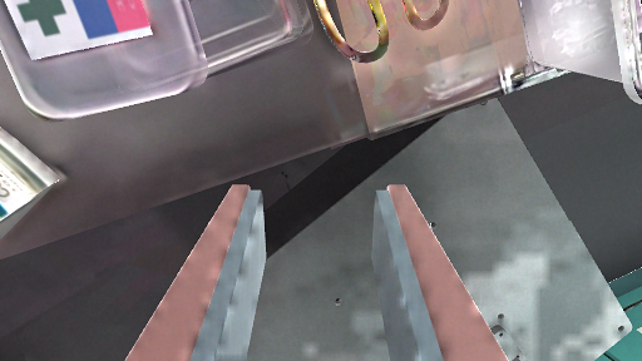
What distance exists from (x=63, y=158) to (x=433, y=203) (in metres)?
0.533

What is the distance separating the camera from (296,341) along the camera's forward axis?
0.676m

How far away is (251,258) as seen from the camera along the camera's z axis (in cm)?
8.7

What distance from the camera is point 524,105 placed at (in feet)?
3.567

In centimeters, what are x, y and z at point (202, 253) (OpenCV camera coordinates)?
(-2.1, 1.3, 7.7)

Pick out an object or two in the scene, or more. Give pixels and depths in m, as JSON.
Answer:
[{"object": "scissors", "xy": [383, 44], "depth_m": 0.235}]

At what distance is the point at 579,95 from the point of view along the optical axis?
3.641 ft

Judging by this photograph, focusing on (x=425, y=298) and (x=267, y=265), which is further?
(x=267, y=265)

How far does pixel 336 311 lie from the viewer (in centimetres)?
67.6

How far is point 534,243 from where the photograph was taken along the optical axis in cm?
71.6

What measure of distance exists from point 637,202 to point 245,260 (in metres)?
1.461

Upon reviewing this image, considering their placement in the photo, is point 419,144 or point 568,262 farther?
point 568,262

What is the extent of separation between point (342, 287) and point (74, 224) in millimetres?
485

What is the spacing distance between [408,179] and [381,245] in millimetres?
564

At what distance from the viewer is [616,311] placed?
31.02 inches

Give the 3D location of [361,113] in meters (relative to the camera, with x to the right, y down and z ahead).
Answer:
(0.023, -0.038, 0.248)

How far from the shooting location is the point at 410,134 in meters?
0.654
